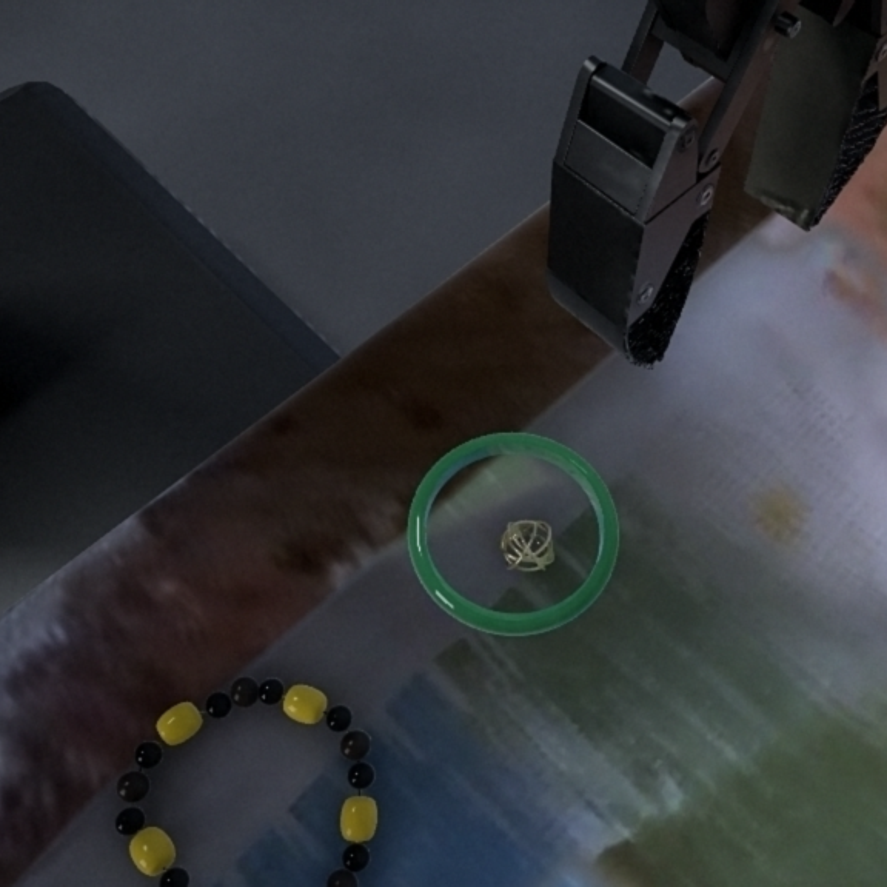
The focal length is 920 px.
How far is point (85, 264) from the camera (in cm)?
76.4
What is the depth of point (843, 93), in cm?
22.8
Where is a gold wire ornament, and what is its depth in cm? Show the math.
Pixel: (515, 527)
Endpoints: (499, 545), (552, 545)
Span in the image = 552 - 499 = 53 px
Physical span: about 2.0 cm
Distance from the camera = focal length * physical span / span in the image = 920 * 2.0 / 53 = 34.7 cm
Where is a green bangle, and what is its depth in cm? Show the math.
Pixel: (430, 482)
Endpoints: (408, 534), (619, 534)
Span in the image = 619 - 408 = 211 px
Physical span: about 7.6 cm
Distance from the camera = focal length * physical span / span in the image = 920 * 7.6 / 211 = 33.1 cm
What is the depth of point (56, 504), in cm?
65.9
